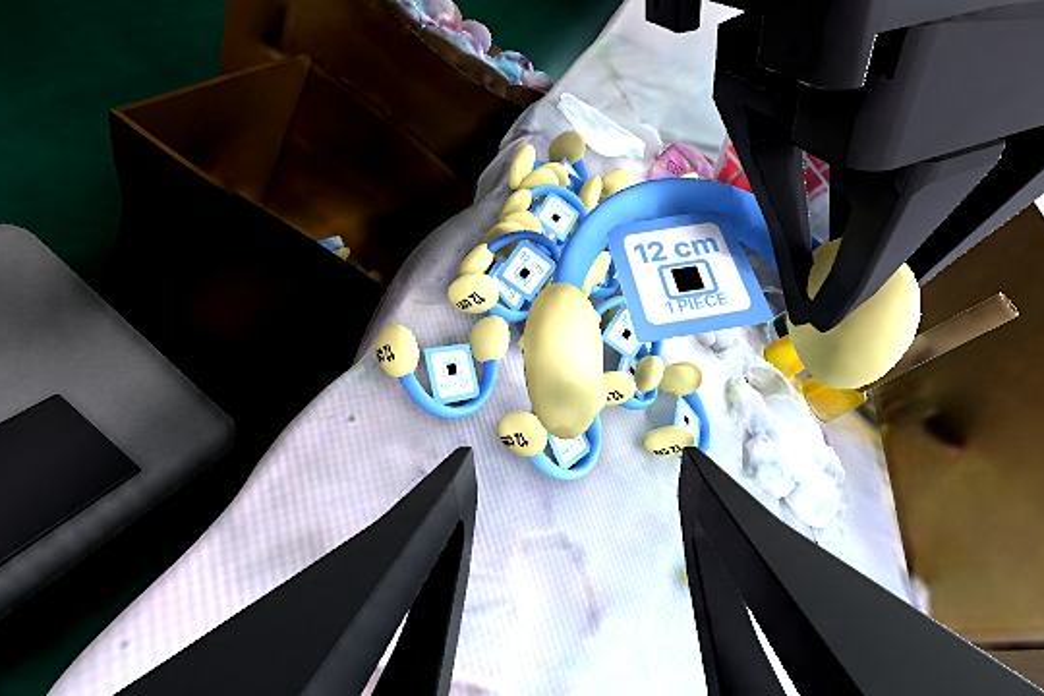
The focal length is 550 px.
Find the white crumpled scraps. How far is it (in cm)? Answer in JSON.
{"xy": [795, 476], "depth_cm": 63.4}
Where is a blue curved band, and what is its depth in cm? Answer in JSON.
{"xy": [693, 289], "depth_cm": 16.9}
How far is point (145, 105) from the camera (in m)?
0.71
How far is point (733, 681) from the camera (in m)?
0.09
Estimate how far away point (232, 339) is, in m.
0.97
